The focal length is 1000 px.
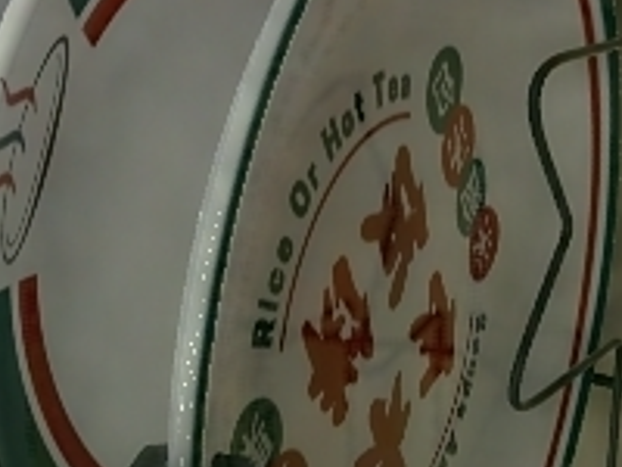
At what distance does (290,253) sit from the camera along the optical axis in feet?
0.576

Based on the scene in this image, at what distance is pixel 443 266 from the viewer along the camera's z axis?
23.8 centimetres

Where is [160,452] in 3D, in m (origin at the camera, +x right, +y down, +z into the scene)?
(-0.021, 0.031, 0.138)

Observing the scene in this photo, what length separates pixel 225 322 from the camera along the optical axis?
0.155 metres

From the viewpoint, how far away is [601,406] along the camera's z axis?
1.057ft

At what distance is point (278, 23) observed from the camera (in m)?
0.129

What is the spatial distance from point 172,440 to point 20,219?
73 mm

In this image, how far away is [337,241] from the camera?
0.190 metres

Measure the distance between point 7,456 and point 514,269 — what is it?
15.0cm

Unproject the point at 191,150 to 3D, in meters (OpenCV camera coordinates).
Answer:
(-0.027, -0.018, 0.218)

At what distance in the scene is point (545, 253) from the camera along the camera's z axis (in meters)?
0.281

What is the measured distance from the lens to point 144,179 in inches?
8.21

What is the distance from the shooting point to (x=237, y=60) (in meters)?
0.224

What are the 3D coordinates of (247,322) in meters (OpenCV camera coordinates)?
(-0.011, 0.015, 0.165)
